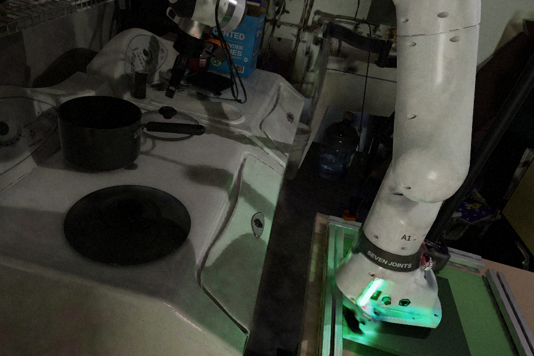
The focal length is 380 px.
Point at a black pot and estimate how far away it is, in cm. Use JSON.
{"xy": [92, 121], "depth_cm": 99.6}
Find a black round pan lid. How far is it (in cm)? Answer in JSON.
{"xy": [152, 220], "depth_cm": 76.3}
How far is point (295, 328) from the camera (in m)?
1.697
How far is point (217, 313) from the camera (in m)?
0.677
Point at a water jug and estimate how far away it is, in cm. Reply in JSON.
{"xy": [338, 150], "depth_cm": 266.9}
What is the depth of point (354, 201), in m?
1.050
